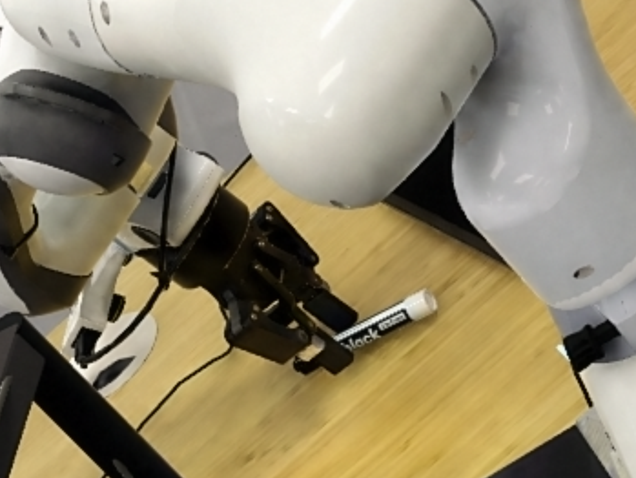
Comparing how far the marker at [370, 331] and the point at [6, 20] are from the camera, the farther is the marker at [370, 331].
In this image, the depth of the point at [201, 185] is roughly 3.45m.
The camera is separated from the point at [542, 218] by 2.77m.
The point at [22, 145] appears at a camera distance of 2.97m.
